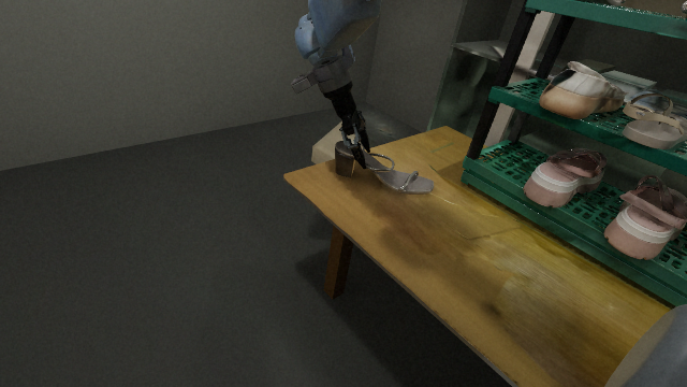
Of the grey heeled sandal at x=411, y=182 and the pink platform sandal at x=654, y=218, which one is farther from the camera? the grey heeled sandal
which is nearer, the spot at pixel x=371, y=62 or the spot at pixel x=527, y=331 the spot at pixel x=527, y=331
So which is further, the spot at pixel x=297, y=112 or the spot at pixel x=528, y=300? the spot at pixel x=297, y=112
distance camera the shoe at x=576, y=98 68.0cm
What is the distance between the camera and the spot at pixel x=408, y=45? 207.3cm
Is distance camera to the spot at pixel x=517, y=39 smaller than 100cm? yes
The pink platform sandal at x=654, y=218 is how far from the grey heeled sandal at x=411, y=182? 47.7cm
